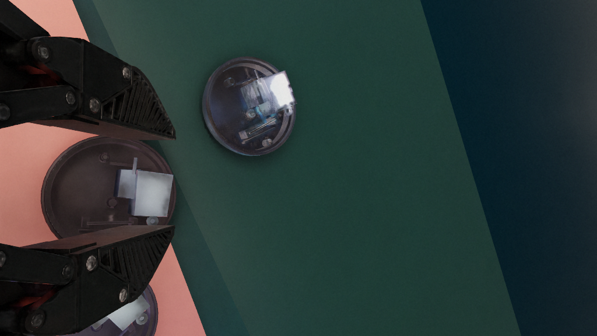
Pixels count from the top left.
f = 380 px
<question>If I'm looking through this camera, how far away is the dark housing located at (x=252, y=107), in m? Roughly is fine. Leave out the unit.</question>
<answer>0.25</answer>
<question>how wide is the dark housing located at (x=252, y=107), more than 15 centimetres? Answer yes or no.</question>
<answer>no</answer>
